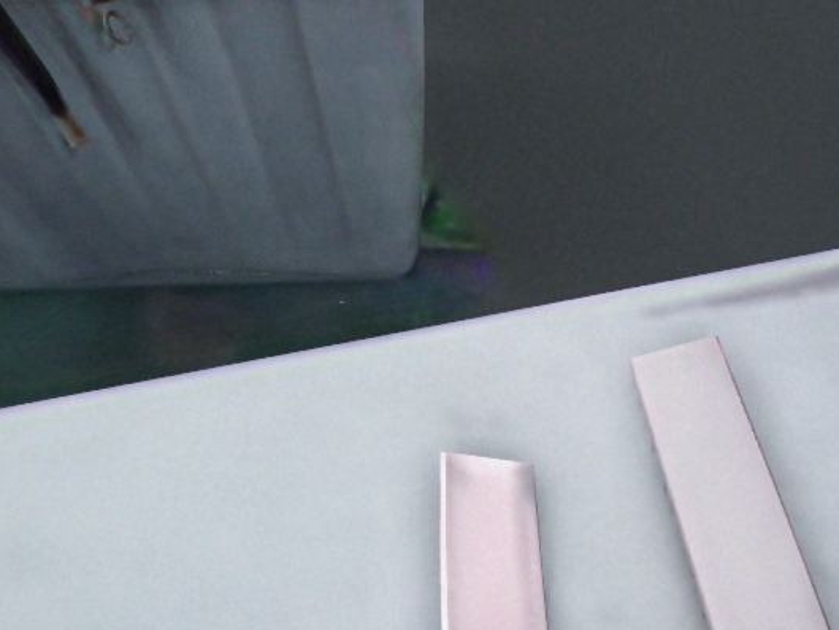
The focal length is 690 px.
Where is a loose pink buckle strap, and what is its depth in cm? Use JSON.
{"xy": [484, 602], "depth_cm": 11.3}
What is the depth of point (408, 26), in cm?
66.4
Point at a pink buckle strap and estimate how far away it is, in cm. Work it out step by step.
Pixel: (697, 426)
Endpoints: (687, 553), (789, 519)
Apparent span = sqrt((789 - 687)**2 + (553 - 519)**2) = 108 px
True span ~ 1.9 cm
Distance = focal length * true span / apparent span = 690 * 1.9 / 108 = 12.1 cm
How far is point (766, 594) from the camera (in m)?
0.12
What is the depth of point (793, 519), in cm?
13.1
